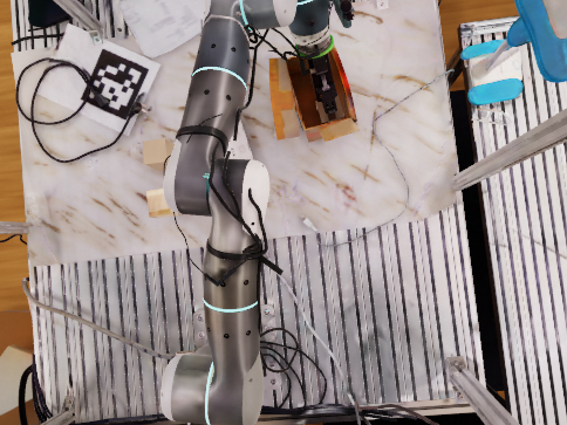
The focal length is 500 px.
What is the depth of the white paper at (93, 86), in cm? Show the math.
True size ≈ 22.0 cm
Edges: (81, 114), (113, 43)
Size in pixels = √((113 − 81)² + (114 − 43)²) = 78 px
Depth = focal length × true size / size in pixels = 500 × 22.0 / 78 = 141.0 cm
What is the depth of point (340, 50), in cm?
135.6
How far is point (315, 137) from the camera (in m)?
1.316
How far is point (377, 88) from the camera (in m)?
1.340
